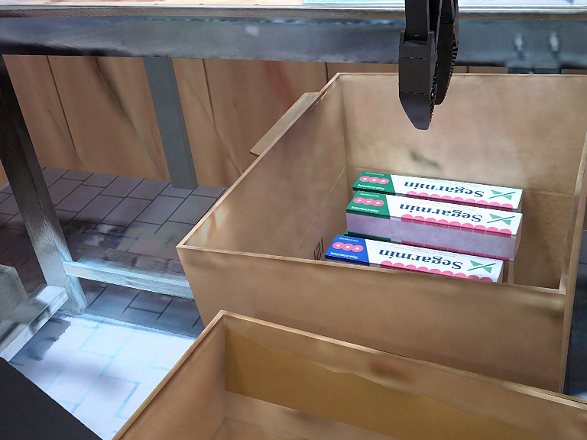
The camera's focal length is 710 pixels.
* **proximity winner pixel <523, 198> vs pixel <113, 362>:** pixel <523, 198>
* **line length pixel <433, 68> to pixel <103, 335>:** 1349 millimeters
* **pixel <289, 245> depth (from camera):** 757 millimeters
